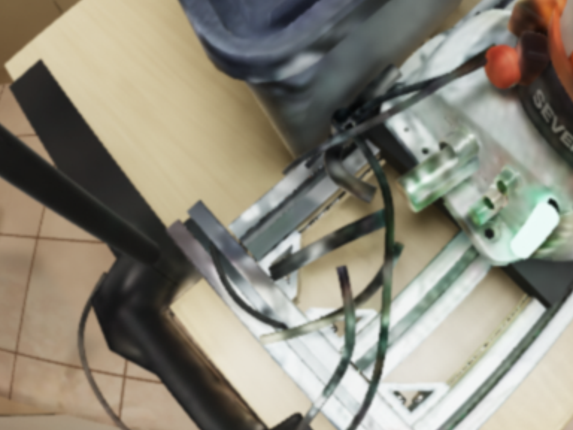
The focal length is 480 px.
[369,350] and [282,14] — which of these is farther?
[369,350]

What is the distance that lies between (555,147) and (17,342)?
1323 millimetres

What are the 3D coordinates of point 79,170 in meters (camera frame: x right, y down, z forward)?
(-0.205, -0.042, 0.441)

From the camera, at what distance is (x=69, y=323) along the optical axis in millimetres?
1138

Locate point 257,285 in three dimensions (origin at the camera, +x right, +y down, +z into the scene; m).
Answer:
(-0.021, 0.052, 0.348)

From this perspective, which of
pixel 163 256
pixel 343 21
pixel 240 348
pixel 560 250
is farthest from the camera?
pixel 163 256

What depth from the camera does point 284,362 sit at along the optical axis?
0.328 meters

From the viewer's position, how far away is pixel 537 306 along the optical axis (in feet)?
1.038

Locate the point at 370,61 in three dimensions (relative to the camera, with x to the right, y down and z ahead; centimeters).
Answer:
(6.6, -11.5, 34.6)

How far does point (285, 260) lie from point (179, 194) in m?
0.134

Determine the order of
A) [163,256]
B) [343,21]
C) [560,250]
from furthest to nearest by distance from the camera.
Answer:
[163,256] → [560,250] → [343,21]

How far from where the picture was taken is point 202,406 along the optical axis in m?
0.356

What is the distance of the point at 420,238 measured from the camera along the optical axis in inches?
15.03

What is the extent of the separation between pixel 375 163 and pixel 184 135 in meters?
0.209

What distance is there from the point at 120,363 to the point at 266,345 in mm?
893

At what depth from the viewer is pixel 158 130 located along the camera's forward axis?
44.5cm

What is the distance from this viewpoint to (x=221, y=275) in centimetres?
33.8

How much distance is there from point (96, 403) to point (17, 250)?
1.687 ft

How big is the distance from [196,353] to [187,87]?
0.257 m

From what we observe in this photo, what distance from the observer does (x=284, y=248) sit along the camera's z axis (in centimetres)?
35.8

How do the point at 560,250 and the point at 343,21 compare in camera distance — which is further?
the point at 560,250

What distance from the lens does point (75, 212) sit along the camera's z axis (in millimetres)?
275

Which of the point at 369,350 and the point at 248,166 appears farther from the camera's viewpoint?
the point at 248,166
